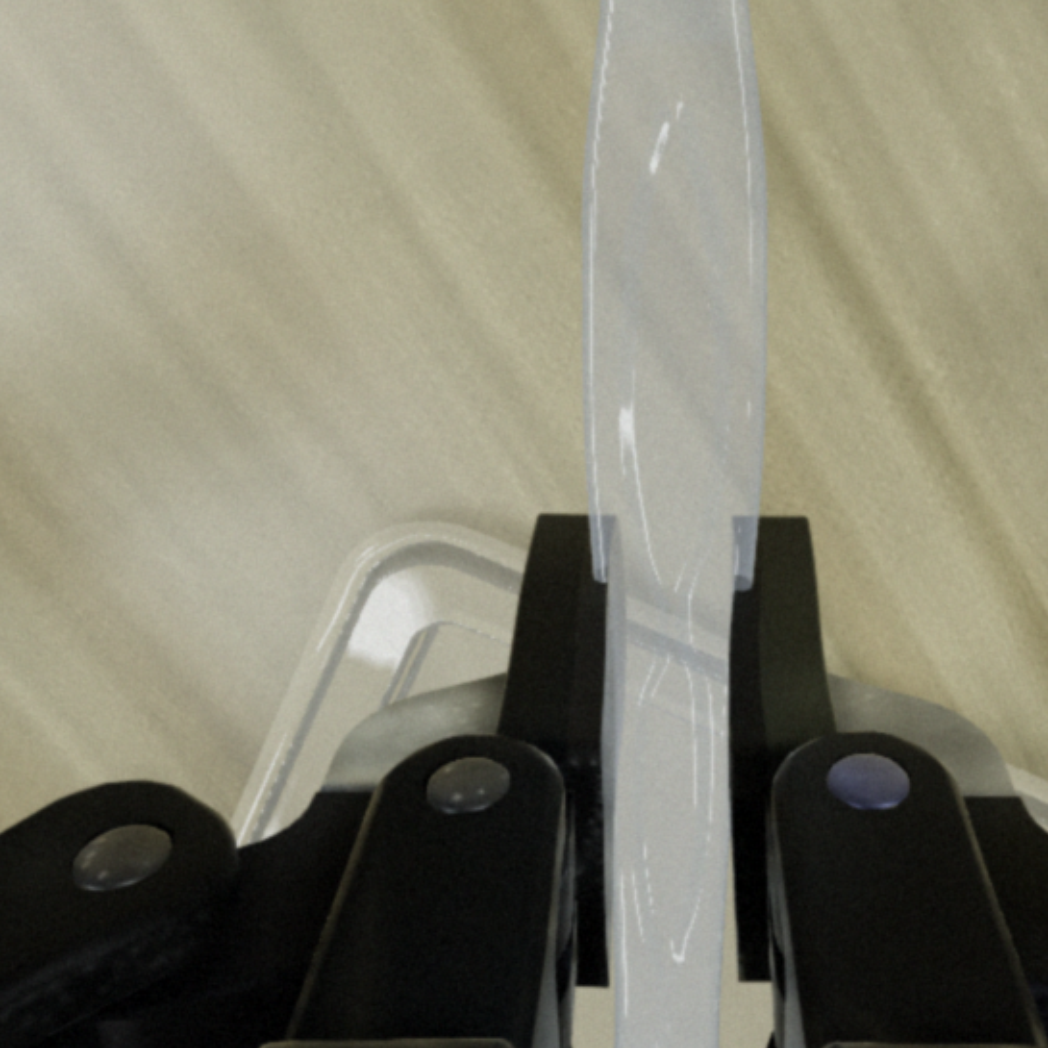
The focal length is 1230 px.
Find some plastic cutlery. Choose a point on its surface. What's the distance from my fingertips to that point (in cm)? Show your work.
Where the fingertips would meet: at (673, 602), depth ≈ 12.1 cm
Plastic cutlery: at (670, 862), depth ≈ 11.1 cm
Ahead = object depth − fingertip depth = 11.1 − 12.1 = -1.0 cm
Right of the fingertips ≈ 0.0 cm
Down from the fingertips ≈ 2.1 cm
Straight-line distance = √(ahead² + right² + down²) = √((-1.0)² + 0.0² + 2.1²) = 2.3 cm
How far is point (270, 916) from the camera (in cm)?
7.2
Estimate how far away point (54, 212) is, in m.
0.181
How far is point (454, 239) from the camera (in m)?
0.180
